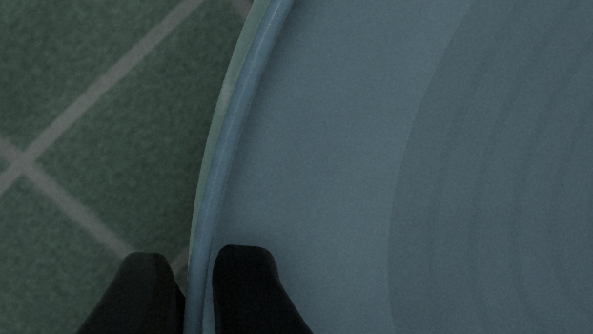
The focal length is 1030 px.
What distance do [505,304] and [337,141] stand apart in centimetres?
4.3

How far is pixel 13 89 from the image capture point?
6.71 inches

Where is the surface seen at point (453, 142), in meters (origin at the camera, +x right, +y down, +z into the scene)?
(0.021, -0.003, 0.137)

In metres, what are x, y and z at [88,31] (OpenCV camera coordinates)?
(-0.035, -0.023, 0.172)

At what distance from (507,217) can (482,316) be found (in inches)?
0.64

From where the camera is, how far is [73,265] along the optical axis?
0.19 m

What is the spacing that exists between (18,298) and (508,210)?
9.2 centimetres

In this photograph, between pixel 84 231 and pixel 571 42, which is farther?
pixel 84 231

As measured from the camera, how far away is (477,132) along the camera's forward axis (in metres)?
0.14

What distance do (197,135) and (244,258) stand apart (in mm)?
83

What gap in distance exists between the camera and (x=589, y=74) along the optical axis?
0.14 meters

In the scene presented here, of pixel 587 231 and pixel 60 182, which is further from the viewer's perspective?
pixel 60 182

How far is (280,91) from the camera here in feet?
0.40

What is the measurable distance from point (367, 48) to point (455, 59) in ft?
0.04

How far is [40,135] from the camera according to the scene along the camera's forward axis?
17.6cm

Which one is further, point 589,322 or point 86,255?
point 86,255

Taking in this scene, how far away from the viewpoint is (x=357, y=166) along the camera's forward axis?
0.13m

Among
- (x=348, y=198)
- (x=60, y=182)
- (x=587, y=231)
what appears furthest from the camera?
(x=60, y=182)

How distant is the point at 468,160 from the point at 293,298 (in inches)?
1.18

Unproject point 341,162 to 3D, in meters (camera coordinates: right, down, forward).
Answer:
(0.006, -0.001, 0.131)

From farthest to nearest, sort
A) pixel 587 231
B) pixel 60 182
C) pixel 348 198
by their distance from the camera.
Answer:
pixel 60 182 → pixel 587 231 → pixel 348 198

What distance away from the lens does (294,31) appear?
0.391ft

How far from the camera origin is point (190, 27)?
7.05 inches
